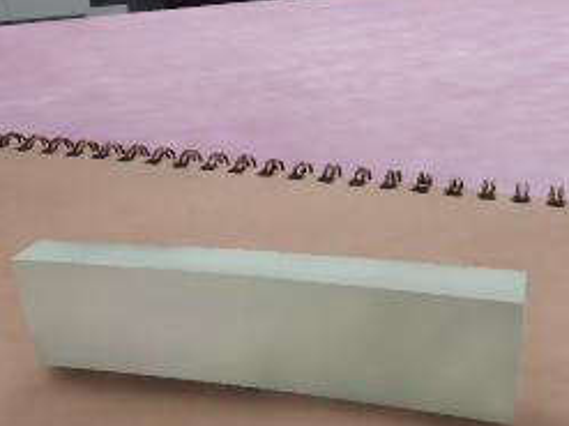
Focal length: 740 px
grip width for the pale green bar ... 0.021m
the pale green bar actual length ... 0.076m
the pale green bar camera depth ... 0.114m
